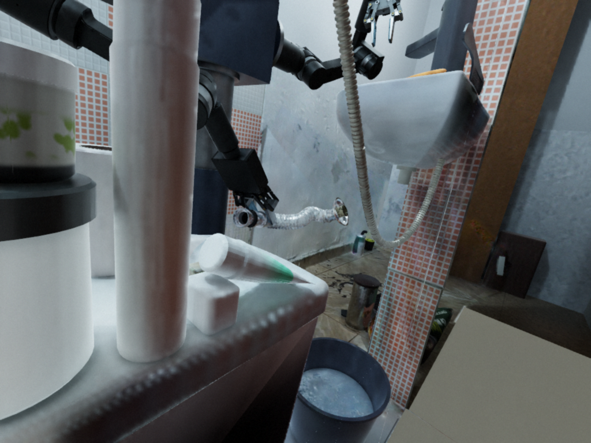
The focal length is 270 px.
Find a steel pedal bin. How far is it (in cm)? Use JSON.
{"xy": [361, 308], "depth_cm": 153.9}
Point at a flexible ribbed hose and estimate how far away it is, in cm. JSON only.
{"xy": [358, 137], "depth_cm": 32.8}
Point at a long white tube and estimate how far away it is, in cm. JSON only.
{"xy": [161, 74], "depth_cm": 13.5}
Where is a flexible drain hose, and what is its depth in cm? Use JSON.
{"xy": [339, 209], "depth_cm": 85.2}
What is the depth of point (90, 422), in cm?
14.6
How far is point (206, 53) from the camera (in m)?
0.671
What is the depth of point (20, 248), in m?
0.116
